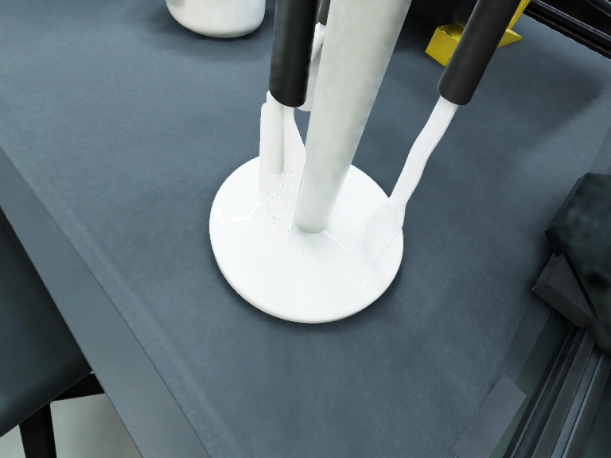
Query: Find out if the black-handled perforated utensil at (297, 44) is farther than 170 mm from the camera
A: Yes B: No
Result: B
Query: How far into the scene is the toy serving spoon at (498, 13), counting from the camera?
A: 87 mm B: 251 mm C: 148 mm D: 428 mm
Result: A
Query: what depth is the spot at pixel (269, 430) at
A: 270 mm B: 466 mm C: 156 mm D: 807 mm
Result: C
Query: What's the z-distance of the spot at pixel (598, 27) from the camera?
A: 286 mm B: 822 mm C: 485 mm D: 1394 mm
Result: C
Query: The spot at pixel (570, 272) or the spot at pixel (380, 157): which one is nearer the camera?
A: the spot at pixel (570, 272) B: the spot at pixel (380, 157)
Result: A
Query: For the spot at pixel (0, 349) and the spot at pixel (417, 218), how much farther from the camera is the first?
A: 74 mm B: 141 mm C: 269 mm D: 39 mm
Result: A
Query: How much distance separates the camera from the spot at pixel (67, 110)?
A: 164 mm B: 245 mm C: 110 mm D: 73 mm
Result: B
